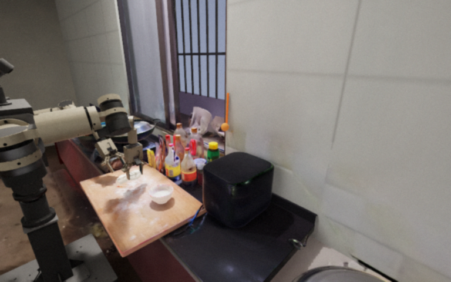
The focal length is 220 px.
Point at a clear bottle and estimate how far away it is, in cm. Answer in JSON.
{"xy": [190, 180], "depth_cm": 123.6}
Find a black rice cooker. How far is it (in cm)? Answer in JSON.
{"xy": [231, 190], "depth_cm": 86.3}
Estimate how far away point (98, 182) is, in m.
1.240
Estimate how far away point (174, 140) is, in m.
1.420
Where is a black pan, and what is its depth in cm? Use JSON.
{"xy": [139, 137], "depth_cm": 143.2}
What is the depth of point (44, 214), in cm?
109.4
